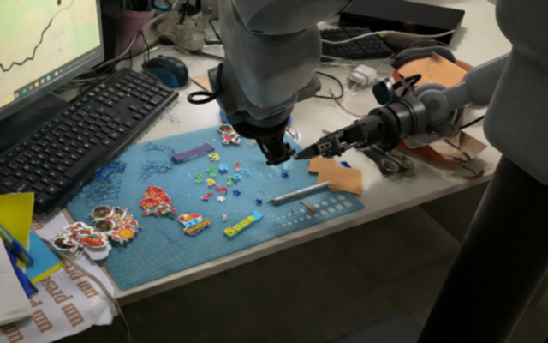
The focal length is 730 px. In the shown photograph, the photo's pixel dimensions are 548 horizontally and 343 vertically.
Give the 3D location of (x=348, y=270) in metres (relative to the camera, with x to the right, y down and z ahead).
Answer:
(0.224, 0.299, 2.205)

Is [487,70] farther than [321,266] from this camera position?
No

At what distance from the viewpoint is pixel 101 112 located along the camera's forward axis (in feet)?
4.198

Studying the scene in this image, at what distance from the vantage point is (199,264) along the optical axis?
41.77 inches

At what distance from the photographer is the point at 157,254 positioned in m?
1.060

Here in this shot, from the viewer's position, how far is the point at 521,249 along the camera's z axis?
3.399 feet

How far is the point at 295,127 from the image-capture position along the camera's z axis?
140.6 centimetres

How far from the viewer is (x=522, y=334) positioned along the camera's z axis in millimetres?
2125

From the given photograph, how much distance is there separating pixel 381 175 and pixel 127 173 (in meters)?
0.457

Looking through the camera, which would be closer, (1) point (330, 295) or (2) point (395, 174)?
(2) point (395, 174)

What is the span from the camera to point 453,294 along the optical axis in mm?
1147

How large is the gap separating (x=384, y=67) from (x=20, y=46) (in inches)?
33.70

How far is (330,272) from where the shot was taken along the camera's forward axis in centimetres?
218.4

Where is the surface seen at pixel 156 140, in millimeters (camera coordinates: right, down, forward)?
(-207, -55, 1284)

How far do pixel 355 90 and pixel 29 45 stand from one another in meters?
0.703

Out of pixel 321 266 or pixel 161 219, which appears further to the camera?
pixel 321 266

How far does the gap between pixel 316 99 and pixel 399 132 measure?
29.7cm

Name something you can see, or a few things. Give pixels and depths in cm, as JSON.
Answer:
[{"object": "white charger", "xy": [357, 74], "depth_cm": 157.9}, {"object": "floral cutout", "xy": [98, 215], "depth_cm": 109.5}, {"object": "black handled scissors", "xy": [378, 156], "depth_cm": 135.6}, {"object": "teal cutting mat", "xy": [169, 248], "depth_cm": 107.4}, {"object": "purple board", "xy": [178, 157], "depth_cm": 124.7}, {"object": "tan sheet", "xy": [345, 179], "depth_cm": 128.7}]
